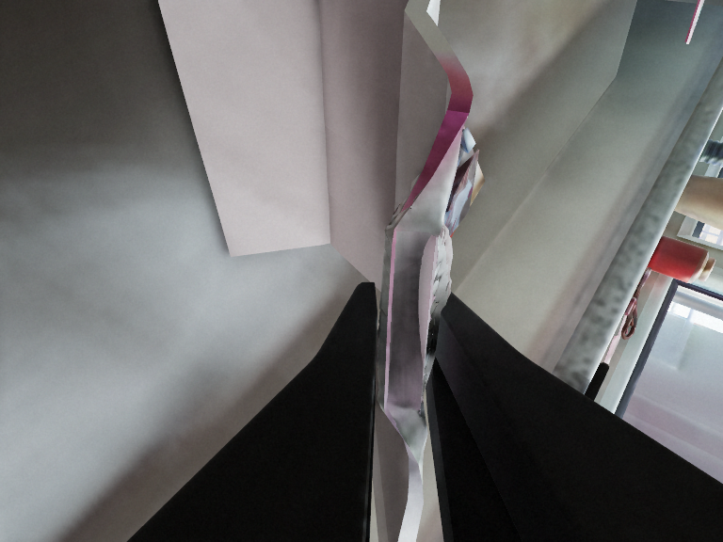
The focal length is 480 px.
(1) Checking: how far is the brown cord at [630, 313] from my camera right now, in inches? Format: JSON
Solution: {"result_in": 23.5}
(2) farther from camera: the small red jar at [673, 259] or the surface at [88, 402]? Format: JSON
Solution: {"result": "small red jar at [673, 259]"}
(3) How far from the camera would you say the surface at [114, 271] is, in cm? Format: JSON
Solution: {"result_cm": 19.4}
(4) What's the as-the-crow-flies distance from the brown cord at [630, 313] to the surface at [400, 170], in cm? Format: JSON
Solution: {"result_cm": 60.3}
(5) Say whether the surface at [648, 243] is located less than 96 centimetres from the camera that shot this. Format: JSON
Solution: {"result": true}
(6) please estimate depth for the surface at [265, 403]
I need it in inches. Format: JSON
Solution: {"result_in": 12.8}
